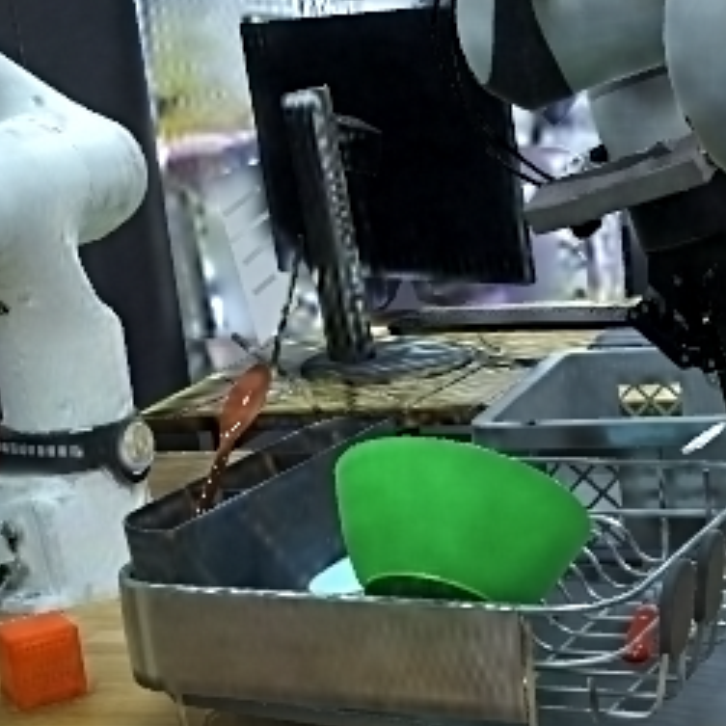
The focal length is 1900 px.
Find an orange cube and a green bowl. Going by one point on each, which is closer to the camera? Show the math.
Orange cube: at (24, 649), depth ≈ 132.6 cm
Green bowl: at (452, 539), depth ≈ 106.8 cm
Compare the depths: 106.8 < 132.6
Closer to the camera: green bowl
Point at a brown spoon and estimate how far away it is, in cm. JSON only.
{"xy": [244, 412], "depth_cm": 130.5}
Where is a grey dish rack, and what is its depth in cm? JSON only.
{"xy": [605, 715], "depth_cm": 108.8}
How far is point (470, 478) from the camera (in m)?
1.07
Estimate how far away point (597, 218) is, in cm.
118.4
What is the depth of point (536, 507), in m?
1.08
